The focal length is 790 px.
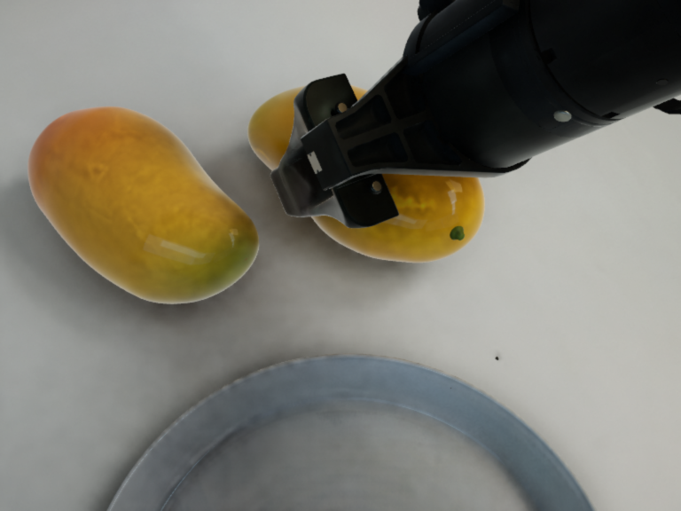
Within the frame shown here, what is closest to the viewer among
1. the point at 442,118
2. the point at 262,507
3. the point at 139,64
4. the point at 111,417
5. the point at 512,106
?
the point at 512,106

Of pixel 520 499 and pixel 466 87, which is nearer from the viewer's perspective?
pixel 466 87

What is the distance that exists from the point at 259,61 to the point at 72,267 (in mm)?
156

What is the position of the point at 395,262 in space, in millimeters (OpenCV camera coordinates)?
(25, 3, 364)

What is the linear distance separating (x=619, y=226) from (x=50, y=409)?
0.884 feet

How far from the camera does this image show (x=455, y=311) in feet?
1.150

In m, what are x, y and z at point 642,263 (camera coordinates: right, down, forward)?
(0.141, 0.004, 0.368)

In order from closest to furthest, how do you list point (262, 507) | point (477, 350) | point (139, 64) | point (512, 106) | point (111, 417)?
point (512, 106)
point (262, 507)
point (111, 417)
point (477, 350)
point (139, 64)

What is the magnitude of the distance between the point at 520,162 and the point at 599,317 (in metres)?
0.096

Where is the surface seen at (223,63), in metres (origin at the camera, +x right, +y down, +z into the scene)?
(-0.064, -0.105, 0.433)

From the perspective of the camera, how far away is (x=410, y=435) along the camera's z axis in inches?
12.41

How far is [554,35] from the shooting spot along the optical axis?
22.8 cm

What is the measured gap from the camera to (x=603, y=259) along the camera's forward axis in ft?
1.210

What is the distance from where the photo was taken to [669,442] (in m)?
0.320

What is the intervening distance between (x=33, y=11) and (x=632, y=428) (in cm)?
38.4

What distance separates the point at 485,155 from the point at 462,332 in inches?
3.77

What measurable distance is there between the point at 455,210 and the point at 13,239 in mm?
203

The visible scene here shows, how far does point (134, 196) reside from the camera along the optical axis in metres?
0.306

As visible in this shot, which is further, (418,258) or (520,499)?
(418,258)

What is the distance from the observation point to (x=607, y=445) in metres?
0.318

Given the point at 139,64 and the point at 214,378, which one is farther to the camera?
the point at 139,64

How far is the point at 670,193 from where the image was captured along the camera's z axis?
1.286ft

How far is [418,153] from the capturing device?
27.7cm
